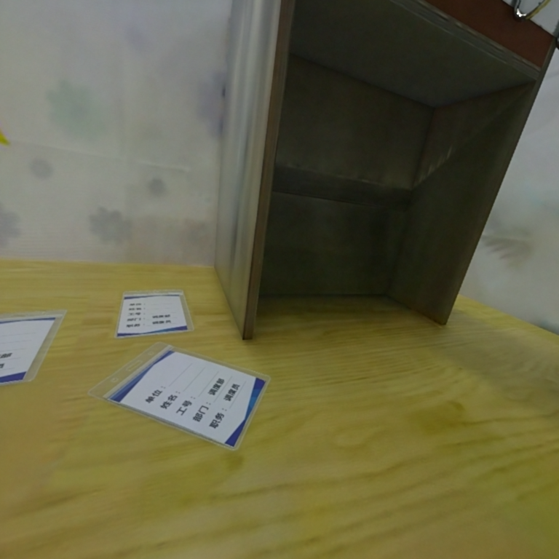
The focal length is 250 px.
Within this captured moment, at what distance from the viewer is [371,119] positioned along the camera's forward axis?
0.379 meters

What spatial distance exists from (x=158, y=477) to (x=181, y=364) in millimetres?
94

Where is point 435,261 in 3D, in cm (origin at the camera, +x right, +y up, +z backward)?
(24.8, 2.8, -40.5)

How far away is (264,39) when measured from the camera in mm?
222

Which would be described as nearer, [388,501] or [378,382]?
[388,501]

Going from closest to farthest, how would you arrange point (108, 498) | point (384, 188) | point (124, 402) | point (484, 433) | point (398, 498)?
1. point (108, 498)
2. point (398, 498)
3. point (124, 402)
4. point (484, 433)
5. point (384, 188)

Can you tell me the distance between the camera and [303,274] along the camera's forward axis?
0.420 m

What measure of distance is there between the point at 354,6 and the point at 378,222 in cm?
27.5

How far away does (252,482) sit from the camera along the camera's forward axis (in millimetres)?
146

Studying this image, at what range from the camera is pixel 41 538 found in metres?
0.112

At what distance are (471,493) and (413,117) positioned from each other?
0.467m

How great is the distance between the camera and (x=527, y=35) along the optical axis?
0.268 meters

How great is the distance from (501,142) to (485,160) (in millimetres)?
23

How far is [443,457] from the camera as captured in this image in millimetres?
179

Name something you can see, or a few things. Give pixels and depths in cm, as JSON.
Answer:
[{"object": "white id card", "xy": [171, 387], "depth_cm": 19.9}]

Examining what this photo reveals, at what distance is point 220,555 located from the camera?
115 millimetres

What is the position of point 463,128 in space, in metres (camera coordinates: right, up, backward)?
(0.266, 0.218, -0.368)

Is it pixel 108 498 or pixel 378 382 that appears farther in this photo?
pixel 378 382
